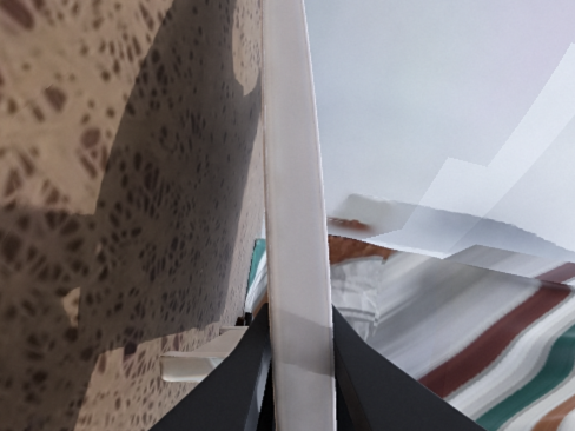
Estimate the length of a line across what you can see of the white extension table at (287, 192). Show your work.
True span ≈ 1.5 cm
Endpoints: (264, 194), (323, 191)
Apparent span = √((323 - 264)² + (194 - 191)²) = 59 px
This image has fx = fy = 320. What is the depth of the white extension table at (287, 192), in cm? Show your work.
Depth = focal length × true span / apparent span = 320 × 1.5 / 59 = 8.1 cm
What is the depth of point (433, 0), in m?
0.241
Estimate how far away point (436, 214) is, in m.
0.590
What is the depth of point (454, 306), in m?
0.484
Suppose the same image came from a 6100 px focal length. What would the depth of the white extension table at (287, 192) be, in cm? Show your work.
Depth = focal length × true span / apparent span = 6100 × 1.5 / 59 = 155.1 cm
